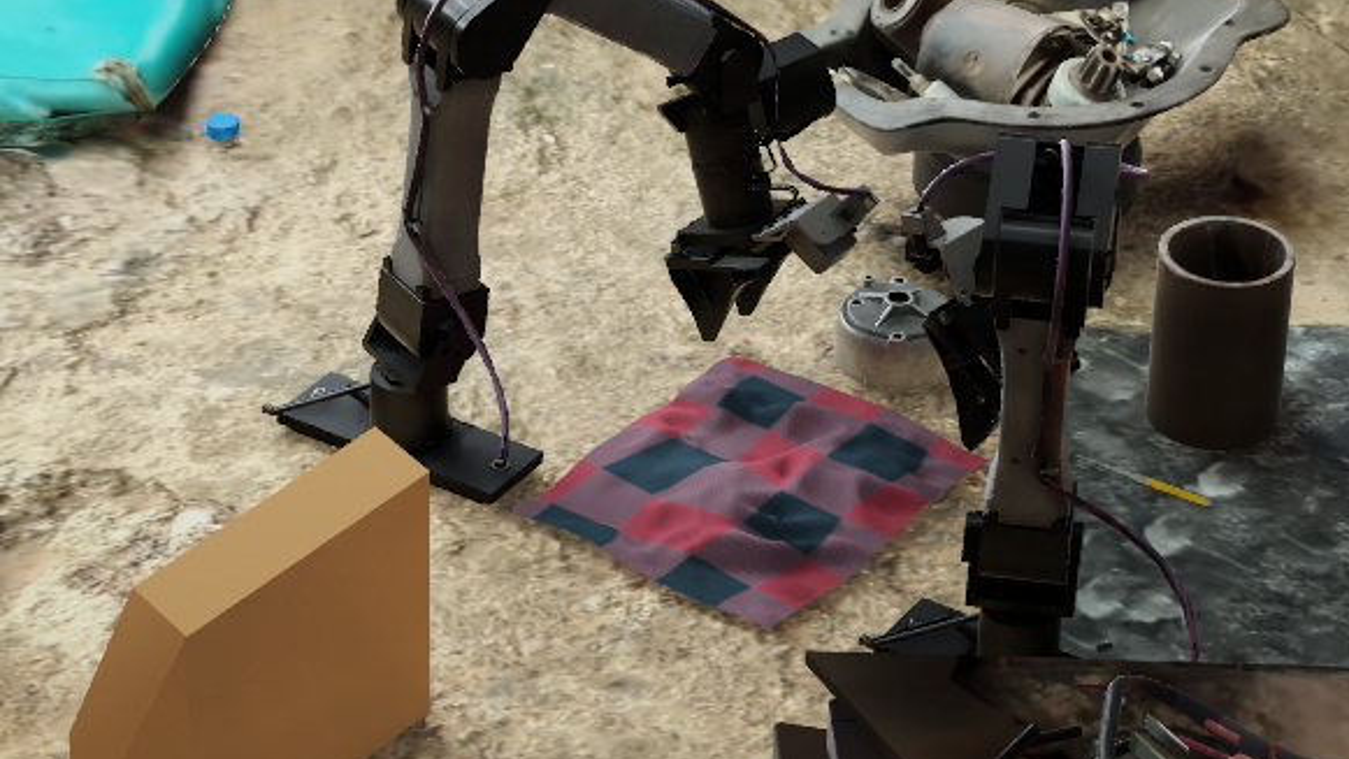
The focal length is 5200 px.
the brown metal tube @ (1222, 328) width: 11cm
est. length of the brown metal tube @ (1222, 328): 19cm
true distance the brown carton @ (231, 644) to the brown metal tube @ (1222, 328): 93cm
